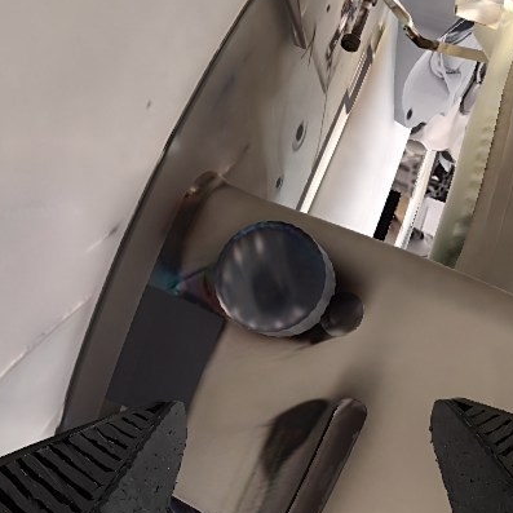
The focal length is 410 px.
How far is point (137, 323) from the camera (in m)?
0.161
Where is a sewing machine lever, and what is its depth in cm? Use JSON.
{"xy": [344, 428], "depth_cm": 12.9}
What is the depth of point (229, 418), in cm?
15.2
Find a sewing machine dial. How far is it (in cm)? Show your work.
Location: (265, 279)
Endpoints: (222, 250), (326, 307)
Apparent size = sqrt((326 - 222)**2 + (307 - 250)**2) = 119 px
Physical size ~ 4.1 cm
Depth = focal length * physical size / apparent size = 410 * 4.1 / 119 = 14.1 cm
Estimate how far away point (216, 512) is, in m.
0.144
